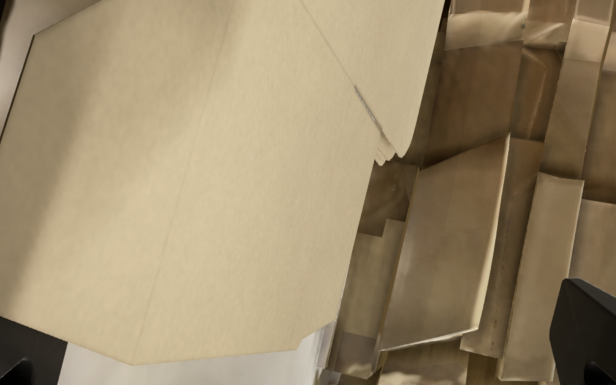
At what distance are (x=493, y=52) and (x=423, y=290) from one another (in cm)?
14.8

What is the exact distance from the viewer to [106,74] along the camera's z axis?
0.319 feet

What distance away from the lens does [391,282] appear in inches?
14.83

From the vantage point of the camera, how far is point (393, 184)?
38.5cm

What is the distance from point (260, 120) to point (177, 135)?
36 millimetres

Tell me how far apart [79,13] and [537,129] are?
1.076ft

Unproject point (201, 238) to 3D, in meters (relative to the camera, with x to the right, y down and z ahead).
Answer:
(-0.023, 0.010, 0.136)

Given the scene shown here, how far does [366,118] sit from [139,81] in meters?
0.14

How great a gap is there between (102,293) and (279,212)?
74mm

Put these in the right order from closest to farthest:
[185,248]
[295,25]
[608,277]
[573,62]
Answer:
[185,248] → [295,25] → [608,277] → [573,62]

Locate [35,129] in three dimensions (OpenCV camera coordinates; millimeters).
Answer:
(-37, -8, 86)

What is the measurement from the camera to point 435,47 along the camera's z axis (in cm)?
40.4

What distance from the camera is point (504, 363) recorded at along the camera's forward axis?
331mm

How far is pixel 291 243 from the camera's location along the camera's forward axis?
0.623ft

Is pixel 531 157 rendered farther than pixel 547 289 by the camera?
Yes

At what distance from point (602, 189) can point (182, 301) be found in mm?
299

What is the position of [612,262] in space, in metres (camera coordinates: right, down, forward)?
(0.161, 0.037, 0.336)

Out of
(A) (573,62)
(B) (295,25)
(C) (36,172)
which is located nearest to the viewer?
(C) (36,172)

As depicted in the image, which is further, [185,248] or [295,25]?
[295,25]

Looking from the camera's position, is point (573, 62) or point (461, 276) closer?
point (461, 276)

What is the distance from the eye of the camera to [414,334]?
338mm

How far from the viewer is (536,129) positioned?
14.64 inches

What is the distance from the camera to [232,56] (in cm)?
13.4
